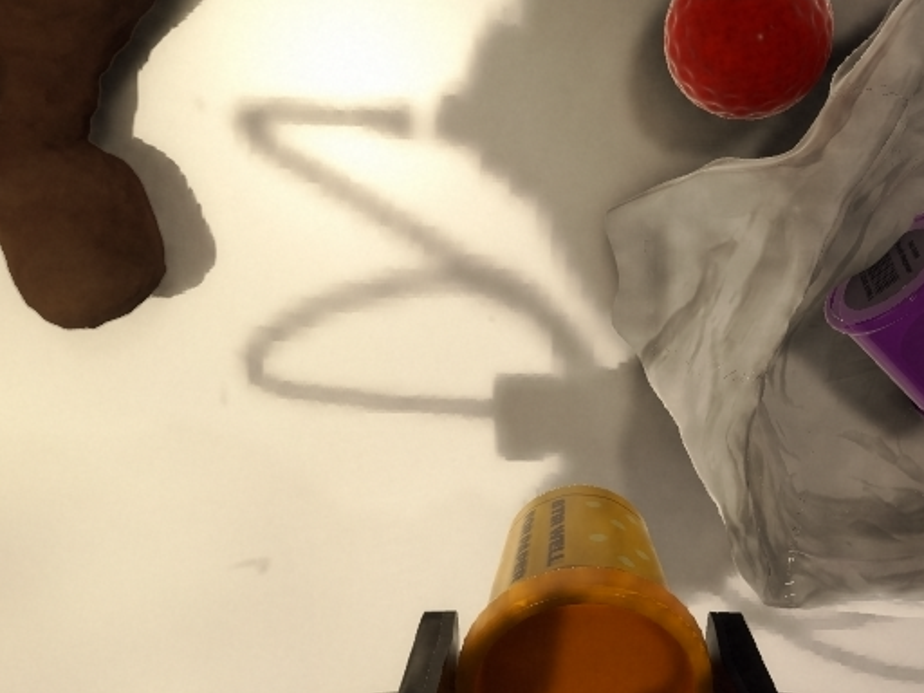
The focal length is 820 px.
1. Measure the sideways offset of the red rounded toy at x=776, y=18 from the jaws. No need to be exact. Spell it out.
five centimetres right
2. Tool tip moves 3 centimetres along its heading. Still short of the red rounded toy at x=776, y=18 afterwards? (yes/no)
yes
